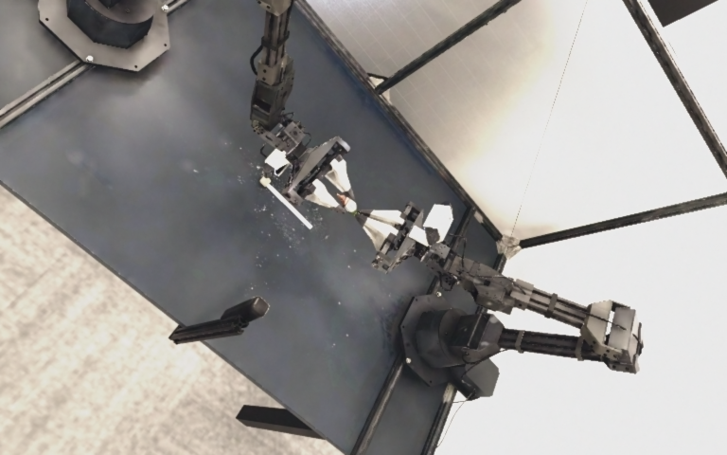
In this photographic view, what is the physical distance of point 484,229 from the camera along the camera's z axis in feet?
4.743

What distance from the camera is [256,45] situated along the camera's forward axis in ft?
3.596

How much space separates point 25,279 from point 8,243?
0.352 feet

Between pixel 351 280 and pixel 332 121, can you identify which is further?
pixel 332 121

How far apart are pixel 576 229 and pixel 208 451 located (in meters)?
1.270

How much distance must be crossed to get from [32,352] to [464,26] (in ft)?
4.469

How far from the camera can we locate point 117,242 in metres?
0.830

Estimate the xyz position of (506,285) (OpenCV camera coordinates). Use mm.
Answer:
(260, 105, 902)

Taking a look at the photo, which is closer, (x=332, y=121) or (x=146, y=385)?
(x=332, y=121)

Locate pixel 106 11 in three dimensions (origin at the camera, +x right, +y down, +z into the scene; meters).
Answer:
(-0.407, -0.341, 0.788)

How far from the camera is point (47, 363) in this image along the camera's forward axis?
1346 mm

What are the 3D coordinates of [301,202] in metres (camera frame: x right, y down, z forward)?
(-0.111, -0.045, 0.890)

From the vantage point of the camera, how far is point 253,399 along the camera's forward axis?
1.671 metres

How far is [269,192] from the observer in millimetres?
1031

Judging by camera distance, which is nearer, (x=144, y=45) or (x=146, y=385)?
(x=144, y=45)

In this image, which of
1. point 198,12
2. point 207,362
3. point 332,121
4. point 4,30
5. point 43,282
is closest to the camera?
point 4,30

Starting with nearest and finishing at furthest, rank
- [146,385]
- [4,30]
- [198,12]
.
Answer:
1. [4,30]
2. [198,12]
3. [146,385]

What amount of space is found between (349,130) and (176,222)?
0.491m

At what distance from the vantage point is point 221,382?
161.8cm

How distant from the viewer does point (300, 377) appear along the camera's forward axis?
3.210 feet

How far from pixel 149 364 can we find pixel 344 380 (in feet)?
2.514

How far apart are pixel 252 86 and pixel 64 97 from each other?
14.17 inches

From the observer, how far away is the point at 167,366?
1529 millimetres
